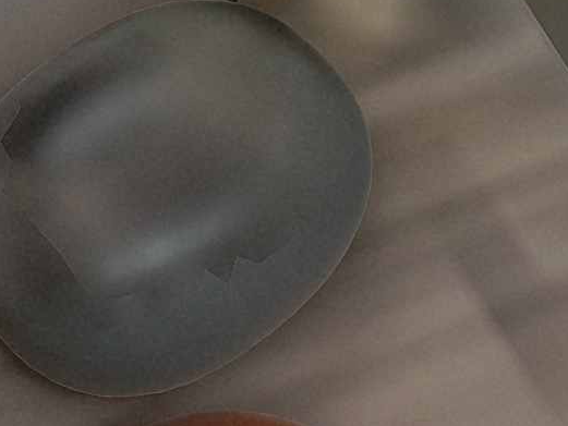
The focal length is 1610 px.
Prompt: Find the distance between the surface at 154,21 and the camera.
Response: That's 9.1 inches.

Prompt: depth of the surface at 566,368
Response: 9.6 inches from the camera.

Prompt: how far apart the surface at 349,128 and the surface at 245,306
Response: Best guess: 1.2 inches.

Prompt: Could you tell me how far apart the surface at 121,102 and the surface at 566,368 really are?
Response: Straight line: 3.1 inches.

